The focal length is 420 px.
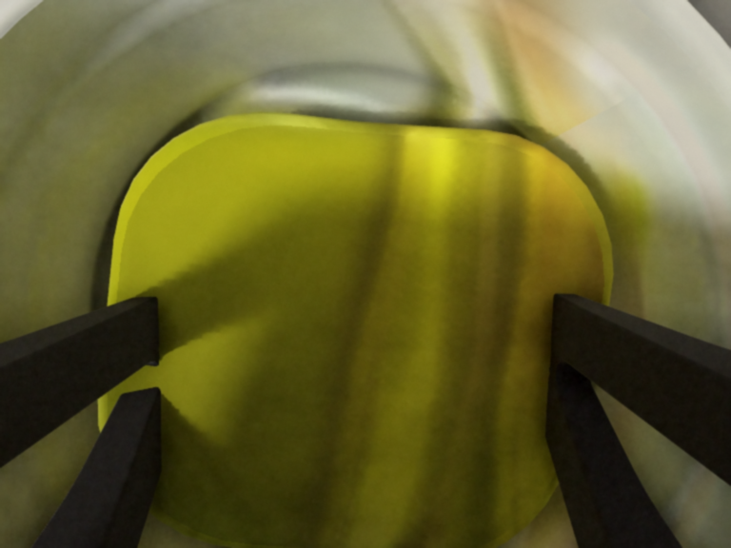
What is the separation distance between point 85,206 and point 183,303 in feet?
0.095

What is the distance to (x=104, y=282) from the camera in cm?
8.7

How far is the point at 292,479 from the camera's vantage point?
2.97 inches

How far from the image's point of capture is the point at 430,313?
0.243 feet

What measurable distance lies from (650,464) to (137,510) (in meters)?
0.086

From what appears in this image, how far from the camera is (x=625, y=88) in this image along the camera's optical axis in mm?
62

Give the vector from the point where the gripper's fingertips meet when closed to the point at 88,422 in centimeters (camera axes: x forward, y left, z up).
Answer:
(0.0, 5.3, -2.2)

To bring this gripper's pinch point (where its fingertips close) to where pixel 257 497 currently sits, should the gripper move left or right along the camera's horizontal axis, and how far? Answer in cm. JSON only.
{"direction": "left", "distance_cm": 1.8}

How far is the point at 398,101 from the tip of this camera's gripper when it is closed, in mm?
43

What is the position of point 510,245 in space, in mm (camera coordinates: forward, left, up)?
(71, -24, 5)

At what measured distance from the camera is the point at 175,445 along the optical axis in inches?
2.82

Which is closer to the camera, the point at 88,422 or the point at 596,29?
the point at 596,29

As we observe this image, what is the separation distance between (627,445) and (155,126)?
10.8 cm

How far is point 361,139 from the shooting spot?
0.070 meters

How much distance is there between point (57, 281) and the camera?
0.078m

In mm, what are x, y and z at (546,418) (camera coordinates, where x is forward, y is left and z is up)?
(74, -32, -25)

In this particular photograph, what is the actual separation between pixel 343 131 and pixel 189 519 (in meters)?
0.071

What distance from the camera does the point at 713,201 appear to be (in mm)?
62

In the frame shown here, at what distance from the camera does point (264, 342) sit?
2.87 inches

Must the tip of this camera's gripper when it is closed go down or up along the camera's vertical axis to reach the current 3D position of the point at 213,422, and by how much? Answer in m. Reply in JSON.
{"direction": "down", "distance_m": 0.018}

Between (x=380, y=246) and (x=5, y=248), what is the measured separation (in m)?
0.059

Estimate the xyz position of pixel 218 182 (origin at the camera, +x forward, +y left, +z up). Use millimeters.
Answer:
(69, 24, 15)

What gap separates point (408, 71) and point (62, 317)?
3.22 inches
